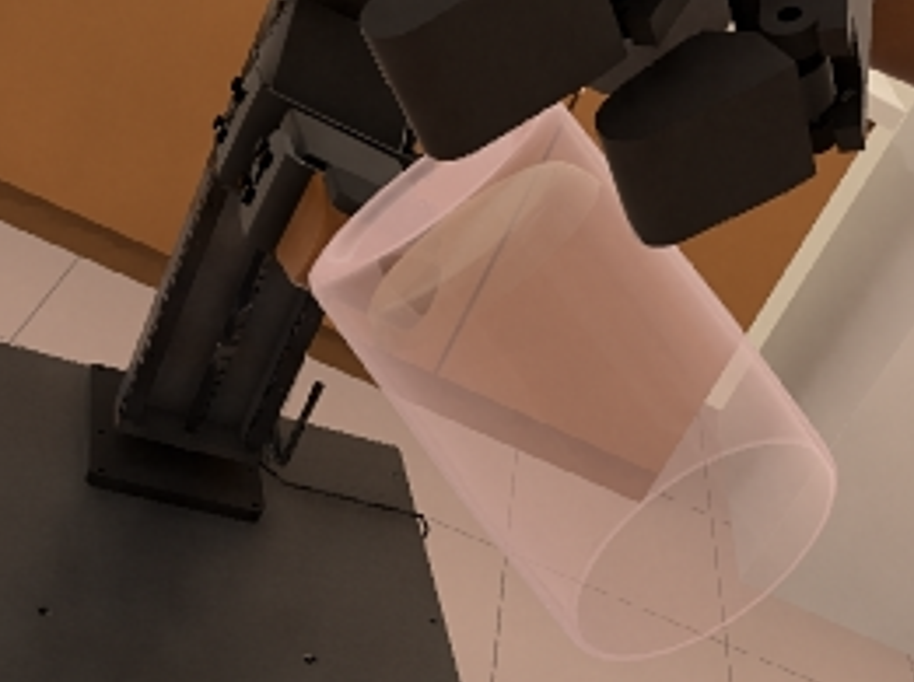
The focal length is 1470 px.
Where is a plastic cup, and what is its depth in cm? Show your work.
Position in the image: (702, 470)
Endpoints: (413, 164), (746, 607)
Span in pixels = sqrt((746 - 413)**2 + (607 - 164)**2) = 554 px
Actual span ~ 9.8 cm
Distance = focal length * actual span / span in pixels = 1470 * 9.8 / 554 = 26.0 cm
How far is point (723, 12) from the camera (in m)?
1.009
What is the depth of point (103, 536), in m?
1.312
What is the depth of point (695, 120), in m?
0.221
